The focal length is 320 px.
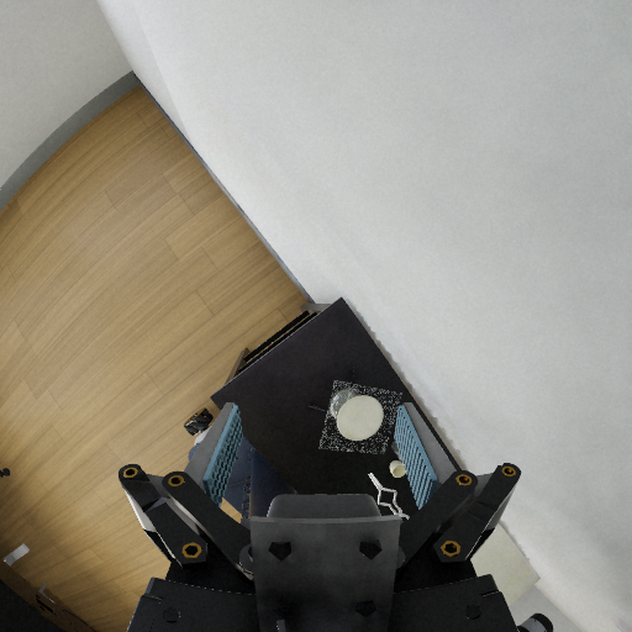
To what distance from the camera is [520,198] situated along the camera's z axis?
0.162 metres

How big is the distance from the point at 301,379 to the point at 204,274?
2.934 ft

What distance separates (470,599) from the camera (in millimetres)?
51

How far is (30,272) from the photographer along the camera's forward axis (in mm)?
1267

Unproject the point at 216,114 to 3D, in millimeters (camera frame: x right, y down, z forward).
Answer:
(-219, -446, 589)

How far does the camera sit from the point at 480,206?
20.0 centimetres

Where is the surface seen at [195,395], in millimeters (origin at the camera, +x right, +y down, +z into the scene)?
(-581, 385, 1445)

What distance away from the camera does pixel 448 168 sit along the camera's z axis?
201 mm

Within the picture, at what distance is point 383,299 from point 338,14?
446 millimetres

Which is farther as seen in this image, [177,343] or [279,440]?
[177,343]

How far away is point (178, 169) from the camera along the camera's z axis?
1.381 metres

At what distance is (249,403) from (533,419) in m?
0.612

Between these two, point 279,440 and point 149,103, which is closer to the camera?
point 279,440

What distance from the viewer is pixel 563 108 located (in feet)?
0.313

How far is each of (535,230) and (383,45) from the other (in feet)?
0.514

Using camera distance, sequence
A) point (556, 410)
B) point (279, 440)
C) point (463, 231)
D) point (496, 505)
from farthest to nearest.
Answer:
point (279, 440), point (556, 410), point (463, 231), point (496, 505)

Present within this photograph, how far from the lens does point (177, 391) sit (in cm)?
143.1

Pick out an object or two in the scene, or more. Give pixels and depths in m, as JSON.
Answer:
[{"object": "wire gauze", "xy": [365, 420], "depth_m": 0.642}]
